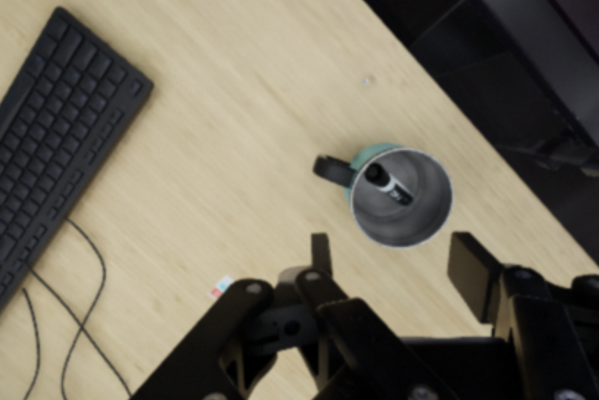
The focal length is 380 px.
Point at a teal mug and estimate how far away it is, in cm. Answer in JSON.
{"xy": [411, 163], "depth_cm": 42.6}
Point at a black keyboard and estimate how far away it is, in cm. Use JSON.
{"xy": [11, 165], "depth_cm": 44.0}
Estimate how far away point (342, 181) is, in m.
0.35
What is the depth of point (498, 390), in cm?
7.8
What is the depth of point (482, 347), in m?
0.09
